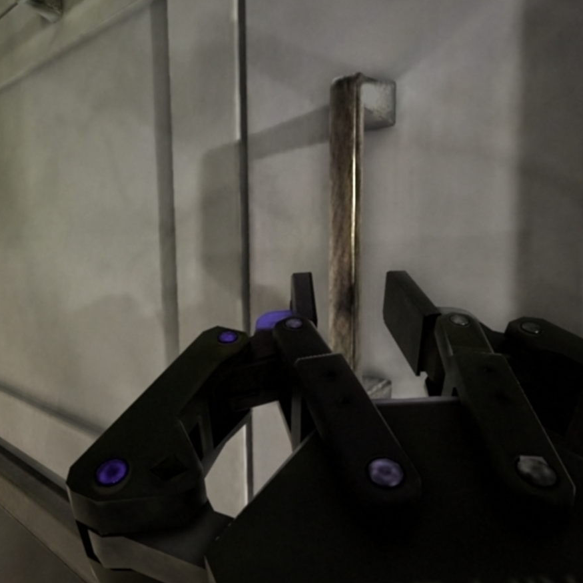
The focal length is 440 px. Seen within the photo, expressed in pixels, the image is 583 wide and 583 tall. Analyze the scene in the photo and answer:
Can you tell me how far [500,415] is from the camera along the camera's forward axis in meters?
0.09

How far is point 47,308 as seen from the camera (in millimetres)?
423

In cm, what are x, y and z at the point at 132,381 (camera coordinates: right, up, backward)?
(-12.6, -7.1, -34.5)

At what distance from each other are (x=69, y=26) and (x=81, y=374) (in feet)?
0.94

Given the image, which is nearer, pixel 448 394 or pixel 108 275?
pixel 448 394

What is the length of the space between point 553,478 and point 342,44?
0.635 ft

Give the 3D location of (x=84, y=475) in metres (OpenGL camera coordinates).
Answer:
(-0.037, -0.033, -0.078)

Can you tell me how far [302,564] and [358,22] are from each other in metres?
0.21

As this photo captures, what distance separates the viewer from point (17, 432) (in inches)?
18.69

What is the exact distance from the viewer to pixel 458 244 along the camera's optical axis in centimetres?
17.9

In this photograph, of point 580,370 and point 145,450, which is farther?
point 580,370

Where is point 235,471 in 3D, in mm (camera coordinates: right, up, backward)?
(-34, -110, -270)

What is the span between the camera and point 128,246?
33.1cm

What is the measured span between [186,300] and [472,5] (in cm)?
21.3

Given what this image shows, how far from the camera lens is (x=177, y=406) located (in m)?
0.09

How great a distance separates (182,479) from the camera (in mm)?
77

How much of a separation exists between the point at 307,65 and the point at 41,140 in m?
0.30

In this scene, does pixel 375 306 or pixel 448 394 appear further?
pixel 375 306

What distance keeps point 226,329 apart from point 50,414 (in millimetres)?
387

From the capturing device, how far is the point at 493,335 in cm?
13.1

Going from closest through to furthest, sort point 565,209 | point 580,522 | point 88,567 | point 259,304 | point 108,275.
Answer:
point 580,522 → point 565,209 → point 259,304 → point 108,275 → point 88,567

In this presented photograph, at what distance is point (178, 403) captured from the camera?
9.5 centimetres

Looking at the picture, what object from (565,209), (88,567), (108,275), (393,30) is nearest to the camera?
(565,209)
